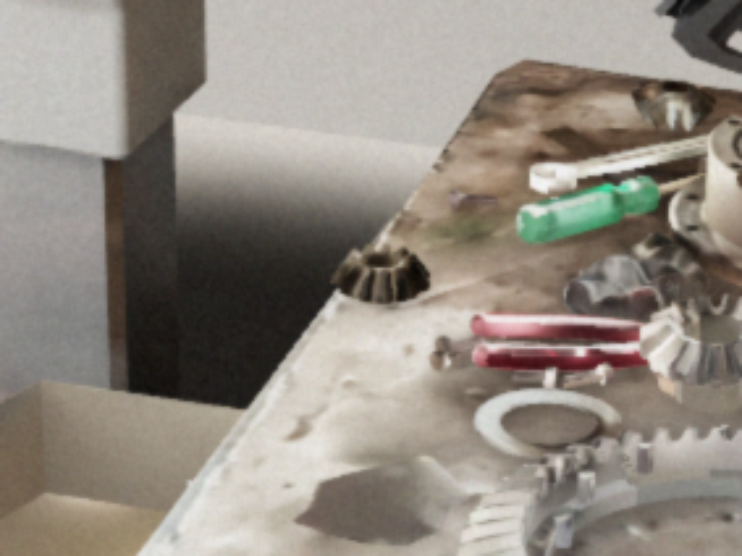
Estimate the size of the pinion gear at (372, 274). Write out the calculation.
Real span ≈ 5.8 cm
Edge pixels: (335, 274), (429, 274)
Span in the image = 429 - 335 = 94 px
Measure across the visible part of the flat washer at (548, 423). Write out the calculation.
Real span ≈ 8.4 cm
Edge pixels: (475, 423), (621, 423)
Span in the image = 621 - 475 = 146 px
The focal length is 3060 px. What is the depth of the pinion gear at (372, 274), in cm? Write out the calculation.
Depth = focal length × real span / span in the image = 3060 × 5.8 / 94 = 188.8 cm
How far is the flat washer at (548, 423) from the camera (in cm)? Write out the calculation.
Depth = focal length × real span / span in the image = 3060 × 8.4 / 146 = 176.1 cm
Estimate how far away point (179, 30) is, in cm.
223.5
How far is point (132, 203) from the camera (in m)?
2.24
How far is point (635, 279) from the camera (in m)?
1.89
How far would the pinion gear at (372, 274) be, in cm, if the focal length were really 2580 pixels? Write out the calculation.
Depth = focal length × real span / span in the image = 2580 × 5.8 / 94 = 159.2 cm
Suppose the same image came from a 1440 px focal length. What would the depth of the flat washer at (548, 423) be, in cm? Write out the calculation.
Depth = focal length × real span / span in the image = 1440 × 8.4 / 146 = 82.8 cm
